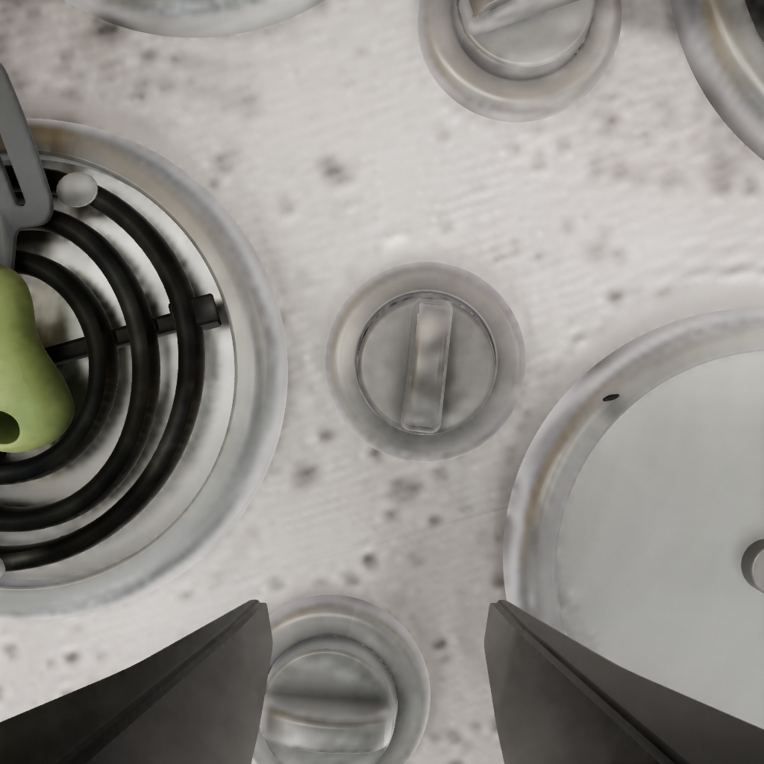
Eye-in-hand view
(1) You're trying to reach the point at (698,549). Move left or right?
Solution: right
(2) If the gripper moves 4 inches in the direction it points, is it still short of the point at (698,549), or not?
Solution: no
(3) After a 5 inches push forward along its pointing axis, is the end effector still shy of the stove knob at (411,348)?
Solution: no
(4) My fingers vs the stove knob at (411,348): how far apart, left to right? Give it in inches.
Solution: right by 0.3
(5) Lateral offset, tool tip to the point at (651,126)? Give it in inches.
Solution: right by 2.9
(6) Need the left-right offset of the point at (530,312) wrt the fingertips. Give it in inches.
Solution: right by 1.6
